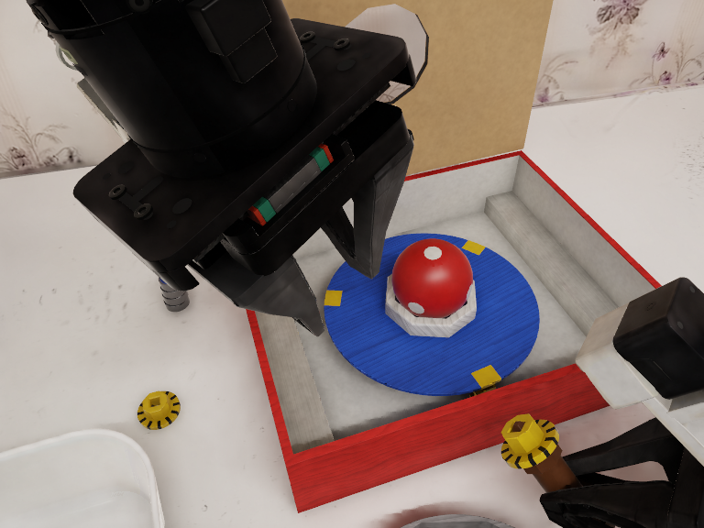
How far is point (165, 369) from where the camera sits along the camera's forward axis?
0.455 meters

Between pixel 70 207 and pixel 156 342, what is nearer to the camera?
pixel 156 342

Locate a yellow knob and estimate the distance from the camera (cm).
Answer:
(541,445), 27.8 cm

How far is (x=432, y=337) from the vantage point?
0.429 m

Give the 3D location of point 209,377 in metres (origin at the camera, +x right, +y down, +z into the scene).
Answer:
(-0.116, 0.092, 0.448)

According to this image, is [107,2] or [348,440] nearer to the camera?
[107,2]

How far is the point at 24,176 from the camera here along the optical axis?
67.0 cm

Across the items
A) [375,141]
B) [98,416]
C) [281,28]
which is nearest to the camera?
[281,28]

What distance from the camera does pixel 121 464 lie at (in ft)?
1.170

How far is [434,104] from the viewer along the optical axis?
47.8 cm

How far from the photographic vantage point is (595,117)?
2.364 feet

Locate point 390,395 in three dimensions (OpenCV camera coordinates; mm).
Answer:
(29, 102, 425)

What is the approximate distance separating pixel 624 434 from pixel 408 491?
15.5 cm

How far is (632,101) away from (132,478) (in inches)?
29.42

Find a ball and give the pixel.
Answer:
[423,291]

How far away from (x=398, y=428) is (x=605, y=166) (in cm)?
46.0

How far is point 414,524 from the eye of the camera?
31.9 cm

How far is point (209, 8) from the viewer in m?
0.119

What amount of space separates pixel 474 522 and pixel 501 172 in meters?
0.345
